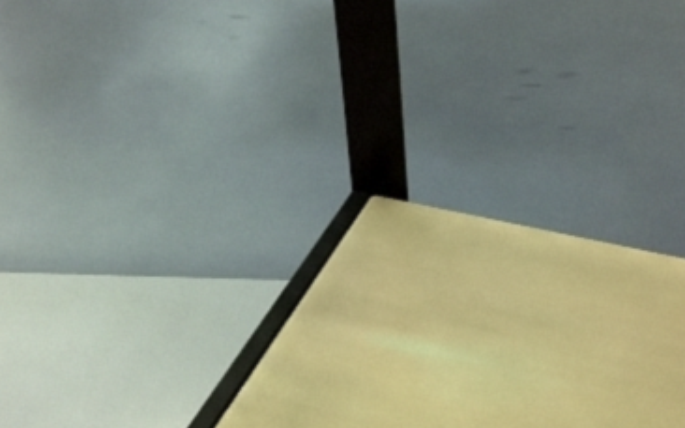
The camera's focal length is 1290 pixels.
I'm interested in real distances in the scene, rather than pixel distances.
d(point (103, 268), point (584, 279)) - 169.2 cm
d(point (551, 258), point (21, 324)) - 163.4 cm
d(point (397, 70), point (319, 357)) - 5.4 cm
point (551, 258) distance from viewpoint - 22.5 cm
